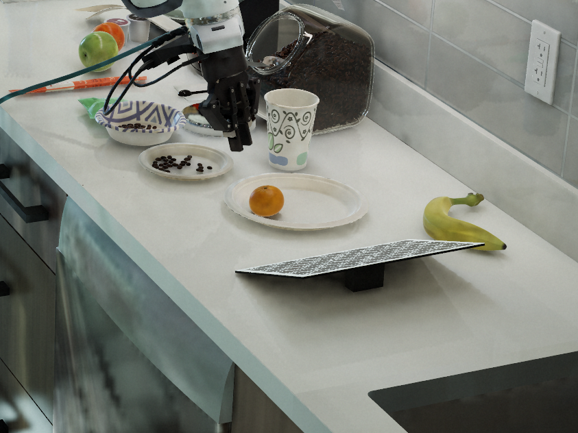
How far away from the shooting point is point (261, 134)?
3374 millimetres

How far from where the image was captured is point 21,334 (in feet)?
11.547

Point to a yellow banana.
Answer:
(432, 210)

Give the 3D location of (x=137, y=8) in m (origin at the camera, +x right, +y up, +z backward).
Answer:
(-0.234, 0.322, -3.067)

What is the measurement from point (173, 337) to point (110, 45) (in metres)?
0.901

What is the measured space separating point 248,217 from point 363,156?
0.379m

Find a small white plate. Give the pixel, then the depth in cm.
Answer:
[175,149], 326.0 cm

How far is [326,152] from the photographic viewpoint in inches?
130.58

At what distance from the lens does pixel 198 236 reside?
296.6cm

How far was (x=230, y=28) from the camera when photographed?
303.4 cm

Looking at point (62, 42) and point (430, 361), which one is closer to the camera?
point (430, 361)

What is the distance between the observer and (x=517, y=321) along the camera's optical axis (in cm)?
276.7

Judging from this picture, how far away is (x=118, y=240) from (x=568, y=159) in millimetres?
690

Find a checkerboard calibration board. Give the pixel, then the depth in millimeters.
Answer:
[362,269], 2812 millimeters

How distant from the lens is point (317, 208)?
3089 mm

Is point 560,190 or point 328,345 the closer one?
point 328,345

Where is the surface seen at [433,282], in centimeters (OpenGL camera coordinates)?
(20.9, -9.6, -286.9)

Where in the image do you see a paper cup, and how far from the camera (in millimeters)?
[286,131], 3196 millimeters

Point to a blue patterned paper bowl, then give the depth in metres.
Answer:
(167, 120), 3.355 metres

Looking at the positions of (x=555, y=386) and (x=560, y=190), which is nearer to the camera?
(x=555, y=386)

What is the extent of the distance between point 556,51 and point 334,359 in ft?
2.116

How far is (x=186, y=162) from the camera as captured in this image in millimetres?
3220
